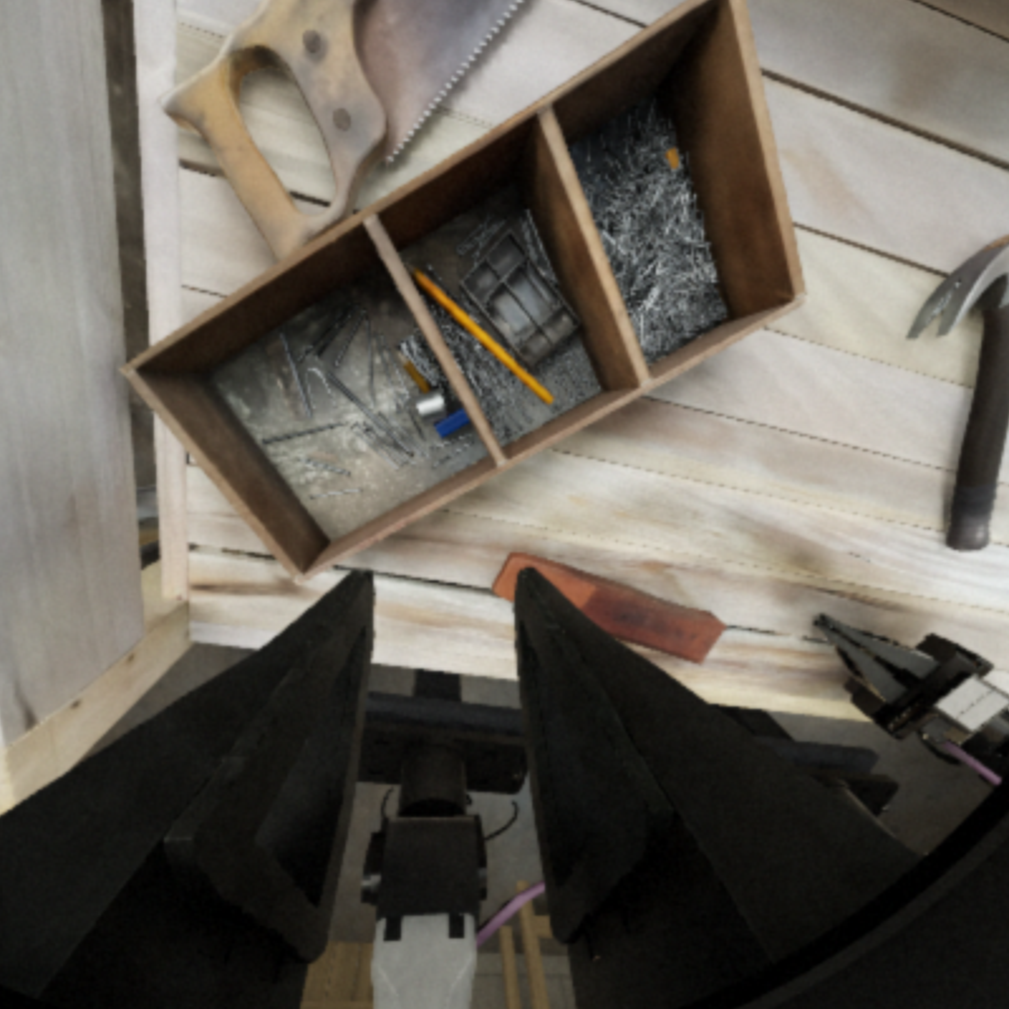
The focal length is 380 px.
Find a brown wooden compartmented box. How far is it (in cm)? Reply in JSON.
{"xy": [710, 41], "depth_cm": 20.6}
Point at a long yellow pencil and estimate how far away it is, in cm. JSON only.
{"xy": [470, 324], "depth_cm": 27.8}
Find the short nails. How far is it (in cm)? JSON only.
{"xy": [674, 180], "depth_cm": 26.1}
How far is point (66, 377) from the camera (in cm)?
20.0
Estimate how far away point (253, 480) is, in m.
0.274
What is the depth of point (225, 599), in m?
0.349
